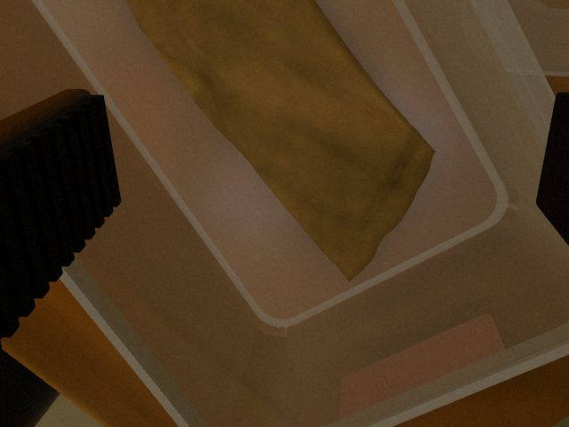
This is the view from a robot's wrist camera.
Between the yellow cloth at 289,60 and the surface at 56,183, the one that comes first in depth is the surface at 56,183.
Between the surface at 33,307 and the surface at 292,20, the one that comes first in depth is the surface at 33,307.
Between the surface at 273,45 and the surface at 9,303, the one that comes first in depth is the surface at 9,303.
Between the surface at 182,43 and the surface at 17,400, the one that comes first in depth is the surface at 182,43.
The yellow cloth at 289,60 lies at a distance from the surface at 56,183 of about 0.080m.
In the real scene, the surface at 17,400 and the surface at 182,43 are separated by 0.344m, point to point.
